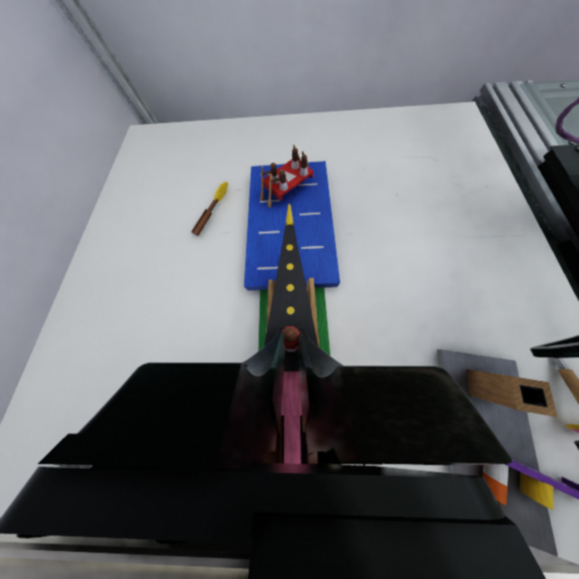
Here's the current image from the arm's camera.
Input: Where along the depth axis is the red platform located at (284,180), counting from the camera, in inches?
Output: About 8.8in.
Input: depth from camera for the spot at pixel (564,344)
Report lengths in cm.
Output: About 8.6cm.
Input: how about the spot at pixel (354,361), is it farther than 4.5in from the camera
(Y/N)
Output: Y.
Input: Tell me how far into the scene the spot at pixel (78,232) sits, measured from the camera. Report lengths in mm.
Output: About 287mm.
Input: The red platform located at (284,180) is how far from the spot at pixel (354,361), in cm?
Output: About 24.5cm.
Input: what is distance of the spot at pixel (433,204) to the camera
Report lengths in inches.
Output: About 10.4in.
